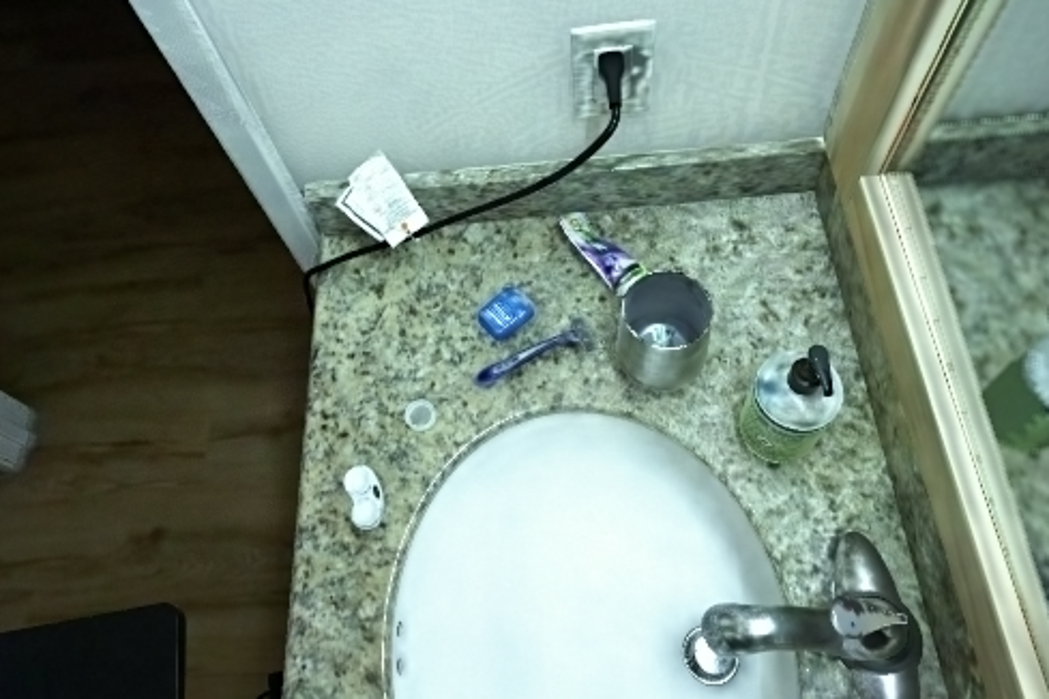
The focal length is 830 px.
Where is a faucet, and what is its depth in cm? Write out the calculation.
Location: (882, 622)
Endpoints: (868, 598), (868, 659)
Size in the image = 659 − 598 = 61 px
Physical size ≈ 4.4 cm
Depth = focal length × physical size / size in the image = 830 × 4.4 / 61 = 59.9 cm
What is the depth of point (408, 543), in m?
0.785
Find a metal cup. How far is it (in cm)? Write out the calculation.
Location: (666, 296)
Endpoints: (656, 389), (673, 270)
Size in the image = √((673 − 656)² + (389 − 270)²) = 120 px
Physical size ≈ 11.6 cm
Depth = focal length × physical size / size in the image = 830 × 11.6 / 120 = 80.2 cm
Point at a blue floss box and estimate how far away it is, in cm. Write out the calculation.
Location: (494, 318)
Endpoints: (488, 332), (525, 295)
Size in the image = √((525 − 488)² + (332 − 295)²) = 52 px
Physical size ≈ 5.5 cm
Depth = focal length × physical size / size in the image = 830 × 5.5 / 52 = 87.8 cm
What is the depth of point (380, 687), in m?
0.723
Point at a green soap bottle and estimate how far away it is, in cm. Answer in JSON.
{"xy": [773, 429], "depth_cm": 69.0}
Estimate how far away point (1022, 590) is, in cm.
55.5
